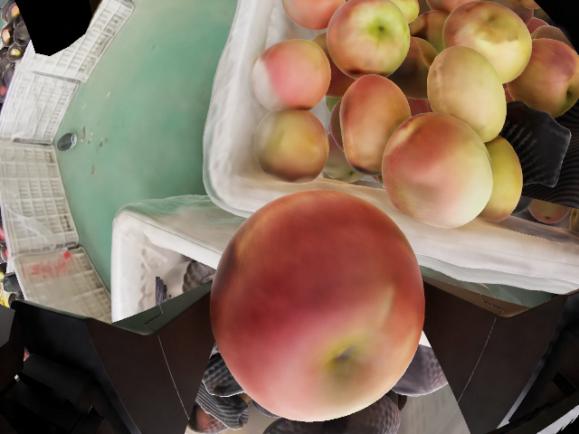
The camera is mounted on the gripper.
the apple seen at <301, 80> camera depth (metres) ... 0.196
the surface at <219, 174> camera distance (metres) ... 0.208
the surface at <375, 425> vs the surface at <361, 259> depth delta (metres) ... 0.159
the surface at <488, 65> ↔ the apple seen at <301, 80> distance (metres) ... 0.144
